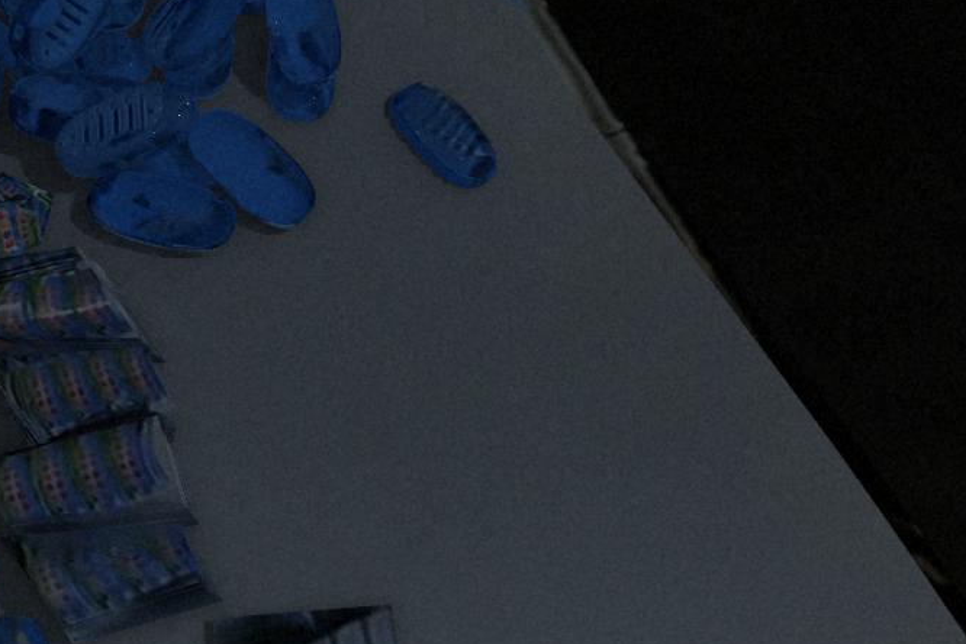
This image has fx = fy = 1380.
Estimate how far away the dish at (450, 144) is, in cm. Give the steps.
Actual size ≈ 10.7 cm
Edges: (400, 91), (488, 179)
Size in the image = √((488 − 400)² + (179 − 91)²) = 124 px
Depth = focal length × actual size / size in the image = 1380 × 10.7 / 124 = 119.1 cm
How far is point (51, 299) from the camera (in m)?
0.956
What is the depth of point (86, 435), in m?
0.911
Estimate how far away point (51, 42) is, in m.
1.079
